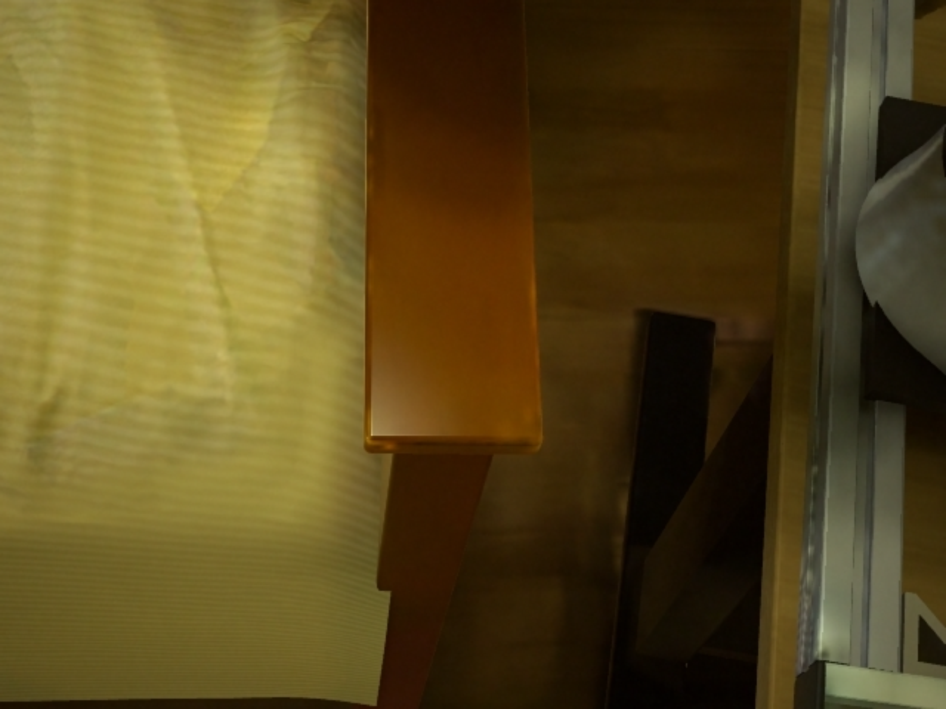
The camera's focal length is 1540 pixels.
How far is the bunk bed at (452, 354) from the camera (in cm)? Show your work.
Actual size ≈ 6.5 cm
Endpoints: (363, 352), (539, 356)
Size in the image = √((539 - 363)² + (356 - 352)²) = 176 px
Distance from the camera = focal length · actual size / size in the image = 1540 · 6.5 / 176 = 56.9 cm
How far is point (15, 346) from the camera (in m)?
0.67
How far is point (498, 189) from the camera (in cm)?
60.1
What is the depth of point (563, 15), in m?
1.75
